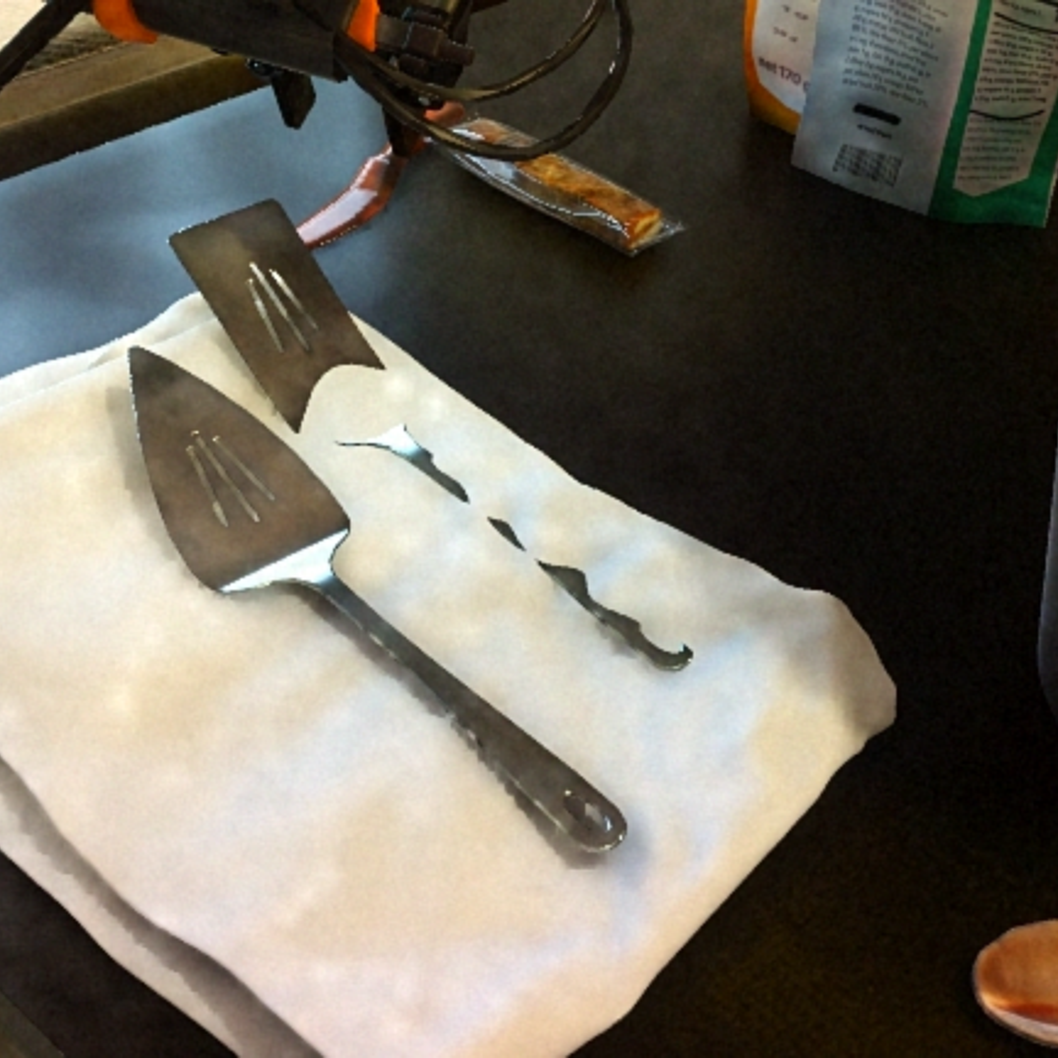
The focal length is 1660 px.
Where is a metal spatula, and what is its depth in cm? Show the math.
Position in the image: (228, 263)
Edge pixels: (219, 215), (322, 376)
Span in the image = √((322 − 219)² + (376 − 215)²) = 191 px
Actual span ≈ 8.0 cm
Depth = focal length × actual span / span in the image = 1660 × 8.0 / 191 = 69.5 cm
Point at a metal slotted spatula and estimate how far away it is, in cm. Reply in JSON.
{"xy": [292, 535], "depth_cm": 60.8}
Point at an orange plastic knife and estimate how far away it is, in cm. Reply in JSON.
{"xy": [351, 214], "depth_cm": 82.0}
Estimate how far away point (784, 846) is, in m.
0.552
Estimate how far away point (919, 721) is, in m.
0.602
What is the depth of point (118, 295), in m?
0.752
